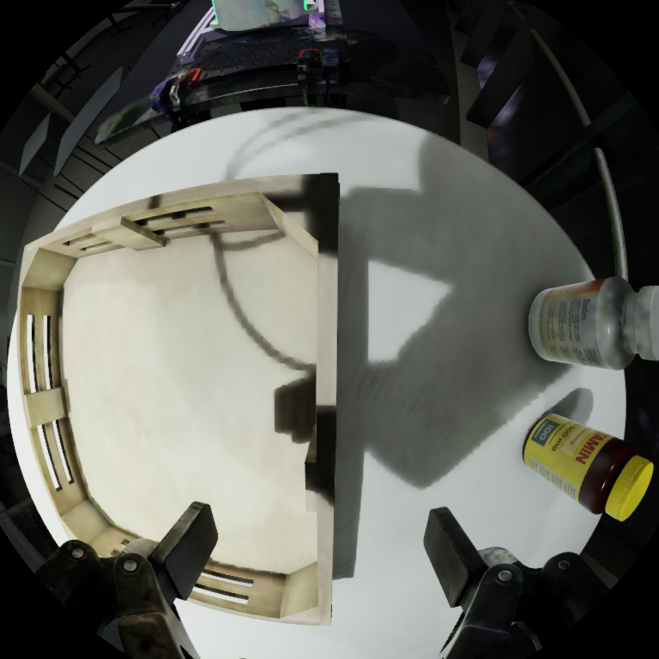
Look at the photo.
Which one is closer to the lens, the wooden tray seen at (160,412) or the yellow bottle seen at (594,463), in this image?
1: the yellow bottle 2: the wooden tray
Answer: 1
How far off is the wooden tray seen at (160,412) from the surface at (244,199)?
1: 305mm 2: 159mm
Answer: 2
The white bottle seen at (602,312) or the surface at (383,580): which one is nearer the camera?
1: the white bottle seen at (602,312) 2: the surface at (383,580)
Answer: 1
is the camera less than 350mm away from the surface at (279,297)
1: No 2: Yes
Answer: 2
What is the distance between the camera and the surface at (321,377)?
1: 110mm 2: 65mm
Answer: 1
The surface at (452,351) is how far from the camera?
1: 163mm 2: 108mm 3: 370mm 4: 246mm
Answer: 1
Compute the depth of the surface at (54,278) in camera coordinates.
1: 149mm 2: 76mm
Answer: 1
